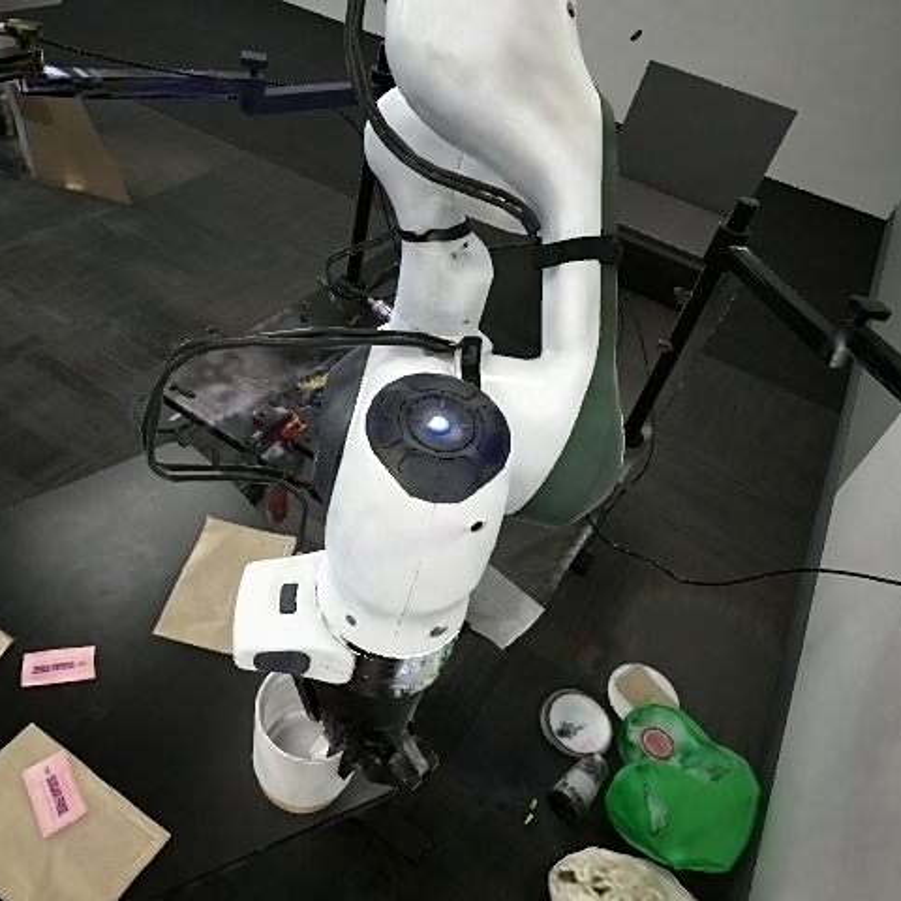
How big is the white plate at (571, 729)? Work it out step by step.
True span: about 15.2 cm
Opposite edges: (580, 694), (580, 754)
Span in pixels = 754 - 694 = 60 px
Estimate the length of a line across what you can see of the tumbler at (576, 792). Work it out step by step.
True span: about 16.9 cm
Opposite edges: (556, 816), (606, 760)
Span in pixels = sqrt((606 - 556)^2 + (816 - 760)^2) = 75 px
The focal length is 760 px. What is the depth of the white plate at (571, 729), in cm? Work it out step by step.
Depth = focal length * true span / span in pixels = 760 * 15.2 / 60 = 192.5 cm
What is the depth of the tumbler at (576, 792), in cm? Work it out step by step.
Depth = focal length * true span / span in pixels = 760 * 16.9 / 75 = 171.3 cm
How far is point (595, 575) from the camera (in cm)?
225.6
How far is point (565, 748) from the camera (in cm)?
181.7
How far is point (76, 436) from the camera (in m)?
2.300
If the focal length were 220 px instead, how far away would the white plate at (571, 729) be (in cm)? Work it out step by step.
Depth = focal length * true span / span in pixels = 220 * 15.2 / 60 = 55.7 cm
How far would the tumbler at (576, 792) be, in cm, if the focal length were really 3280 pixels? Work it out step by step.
Depth = focal length * true span / span in pixels = 3280 * 16.9 / 75 = 739.1 cm
